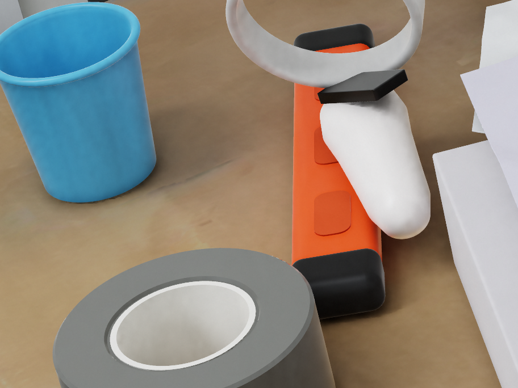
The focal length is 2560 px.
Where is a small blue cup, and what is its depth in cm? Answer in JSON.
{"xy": [97, 142], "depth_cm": 124.3}
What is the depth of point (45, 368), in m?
1.151
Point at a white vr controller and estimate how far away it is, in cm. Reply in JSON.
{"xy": [359, 85], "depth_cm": 118.7}
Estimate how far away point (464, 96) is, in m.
1.281
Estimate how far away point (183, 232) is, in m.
1.225
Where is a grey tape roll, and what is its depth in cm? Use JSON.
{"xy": [172, 368], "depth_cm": 104.5}
